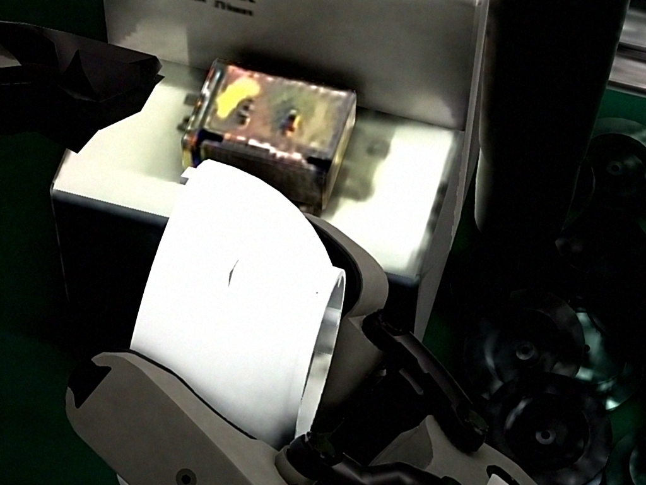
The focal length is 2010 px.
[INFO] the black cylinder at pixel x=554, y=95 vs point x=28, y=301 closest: The black cylinder at pixel x=554, y=95.
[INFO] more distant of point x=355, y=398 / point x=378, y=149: Point x=378, y=149.
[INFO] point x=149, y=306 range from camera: 41.7 cm.
